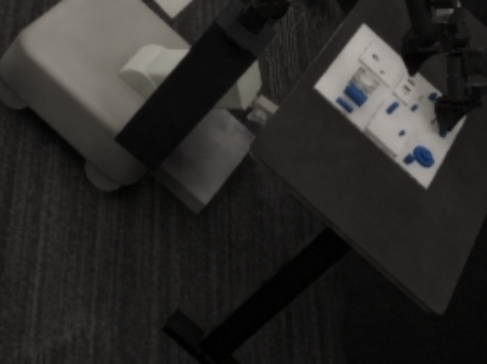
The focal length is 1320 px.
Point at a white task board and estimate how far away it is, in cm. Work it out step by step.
Location: (389, 76)
Edges: (337, 54), (446, 154)
Apparent size = √((446 − 337)² + (154 − 54)²) = 148 px
True size ≈ 38.8 cm
Depth = focal length × true size ÷ apparent size = 1320 × 38.8 ÷ 148 = 346.1 cm
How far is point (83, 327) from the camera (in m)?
3.397
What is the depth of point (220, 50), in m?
3.286
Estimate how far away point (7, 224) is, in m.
3.461
